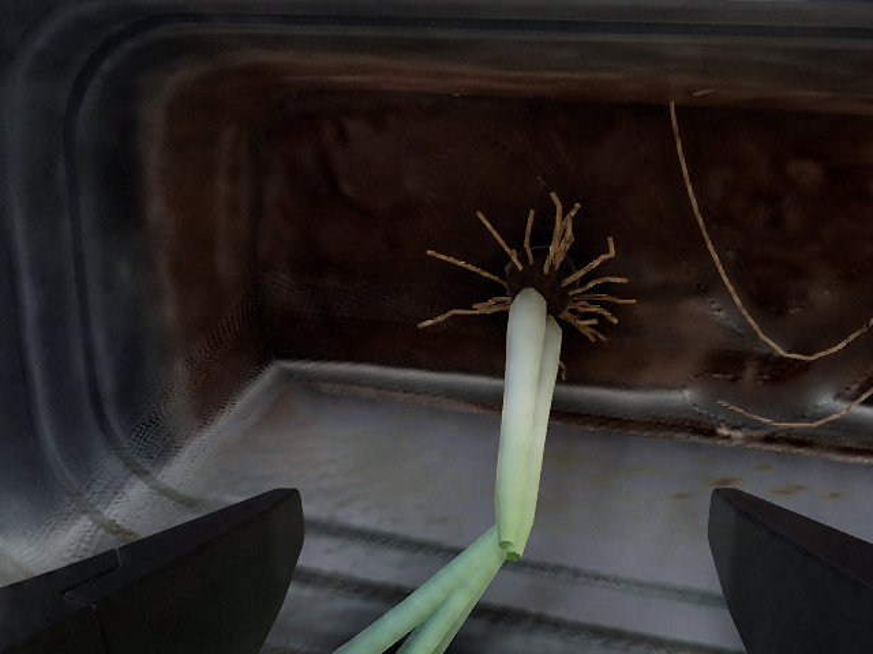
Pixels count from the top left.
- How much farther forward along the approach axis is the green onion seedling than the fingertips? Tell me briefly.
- Something like 54 mm.
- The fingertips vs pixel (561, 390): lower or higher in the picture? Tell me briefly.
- In the picture, the fingertips appear lower than pixel (561, 390).
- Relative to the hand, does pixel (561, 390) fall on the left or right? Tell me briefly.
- Right!
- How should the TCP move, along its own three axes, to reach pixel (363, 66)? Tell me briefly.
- Move 34 mm left, 71 mm up and 71 mm forward.
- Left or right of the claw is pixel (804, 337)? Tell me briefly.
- Hmm, right.
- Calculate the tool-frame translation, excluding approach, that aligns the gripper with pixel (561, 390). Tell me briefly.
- It's 14 mm right and 14 mm down.
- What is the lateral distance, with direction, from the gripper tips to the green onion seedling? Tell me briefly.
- Should be 5 mm right.
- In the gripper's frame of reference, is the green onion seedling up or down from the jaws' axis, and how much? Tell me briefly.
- Target offset 20 mm up.
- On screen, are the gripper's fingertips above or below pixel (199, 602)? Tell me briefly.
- In the photo, the gripper's fingertips are above pixel (199, 602).
